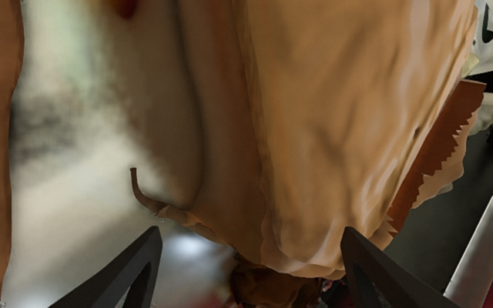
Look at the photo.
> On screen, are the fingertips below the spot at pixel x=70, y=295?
No.
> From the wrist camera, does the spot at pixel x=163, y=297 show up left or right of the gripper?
Left.
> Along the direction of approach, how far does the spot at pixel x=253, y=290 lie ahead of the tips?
Approx. 8.2 cm.
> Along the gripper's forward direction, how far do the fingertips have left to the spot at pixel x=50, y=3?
Approx. 5.1 cm.
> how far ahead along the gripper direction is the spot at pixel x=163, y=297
Approx. 5.0 cm.
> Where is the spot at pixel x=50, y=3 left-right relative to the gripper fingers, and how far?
9.1 cm to the left.
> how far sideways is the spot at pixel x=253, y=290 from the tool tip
0.5 cm to the right.
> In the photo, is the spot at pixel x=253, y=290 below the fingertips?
Yes.
